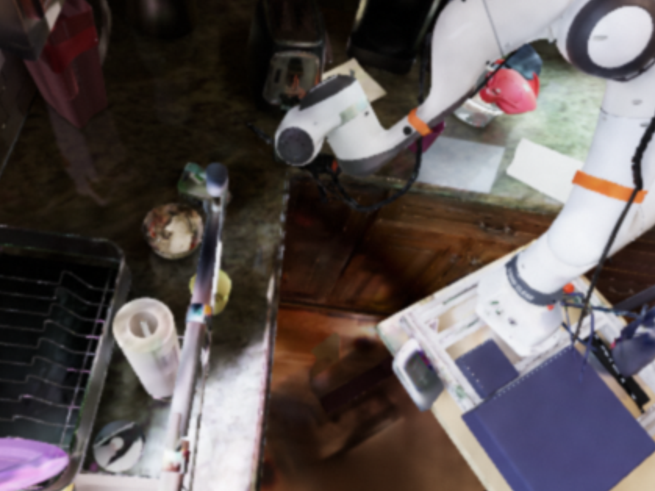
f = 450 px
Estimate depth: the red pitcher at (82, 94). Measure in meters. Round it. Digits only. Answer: 1.0
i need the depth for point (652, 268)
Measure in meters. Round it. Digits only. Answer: 1.5
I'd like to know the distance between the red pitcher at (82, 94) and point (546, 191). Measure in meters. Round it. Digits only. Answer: 1.2
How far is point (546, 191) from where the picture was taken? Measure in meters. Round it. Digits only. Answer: 1.3
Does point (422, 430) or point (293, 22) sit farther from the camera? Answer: point (422, 430)
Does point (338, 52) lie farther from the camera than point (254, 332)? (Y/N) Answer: Y
